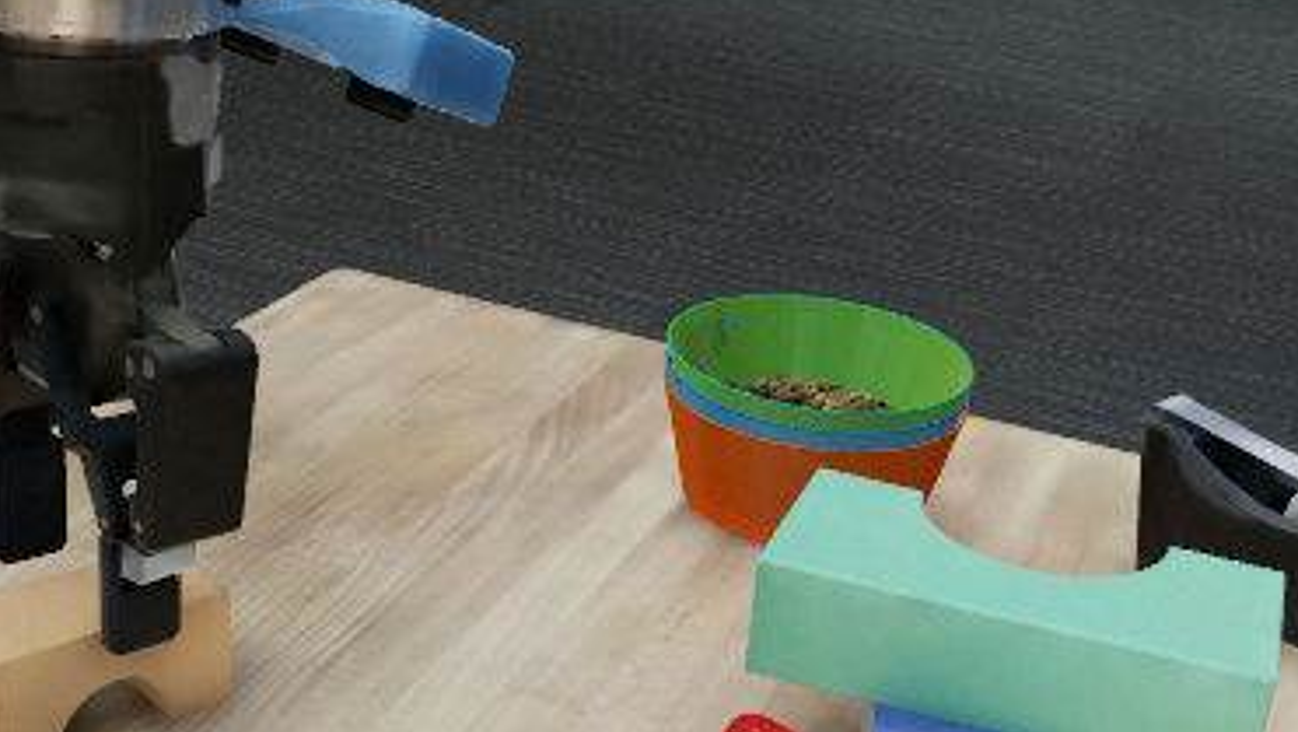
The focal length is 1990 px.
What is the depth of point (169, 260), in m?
0.517
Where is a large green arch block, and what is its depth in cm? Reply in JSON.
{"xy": [851, 618], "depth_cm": 57.8}
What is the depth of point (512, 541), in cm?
73.5
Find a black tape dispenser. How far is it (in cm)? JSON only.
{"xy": [1243, 499], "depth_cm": 72.8}
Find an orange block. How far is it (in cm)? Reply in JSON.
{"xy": [8, 698], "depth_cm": 55.6}
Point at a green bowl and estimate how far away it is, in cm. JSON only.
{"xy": [893, 358], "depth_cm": 81.3}
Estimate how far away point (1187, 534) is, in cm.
74.5
